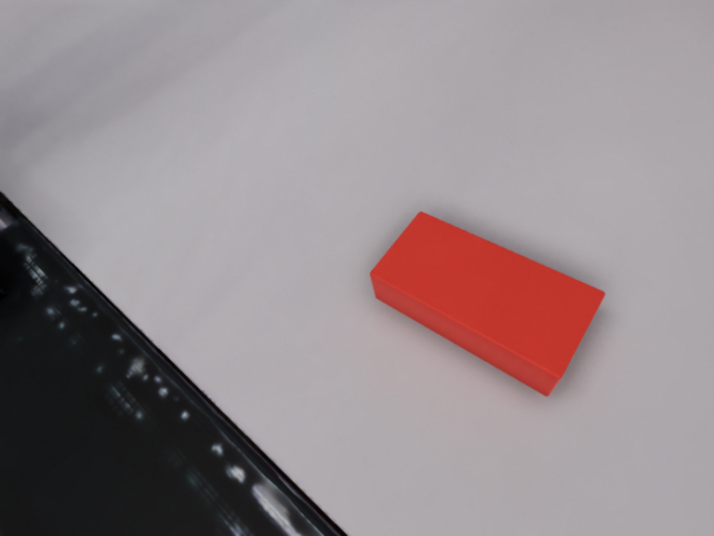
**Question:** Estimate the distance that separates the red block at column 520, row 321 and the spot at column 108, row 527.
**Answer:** 0.106 m

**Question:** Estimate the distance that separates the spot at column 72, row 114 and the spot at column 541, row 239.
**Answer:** 0.217 m

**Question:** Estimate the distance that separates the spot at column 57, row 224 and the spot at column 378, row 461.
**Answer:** 0.148 m

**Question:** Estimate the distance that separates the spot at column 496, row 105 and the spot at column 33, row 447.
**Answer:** 0.180 m

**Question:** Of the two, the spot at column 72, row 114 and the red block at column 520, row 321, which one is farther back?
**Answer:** The spot at column 72, row 114

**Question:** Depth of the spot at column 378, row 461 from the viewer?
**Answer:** 0.098 m

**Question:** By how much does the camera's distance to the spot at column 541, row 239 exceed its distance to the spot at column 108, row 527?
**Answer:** 0.025 m

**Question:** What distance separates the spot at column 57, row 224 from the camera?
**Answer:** 0.162 m

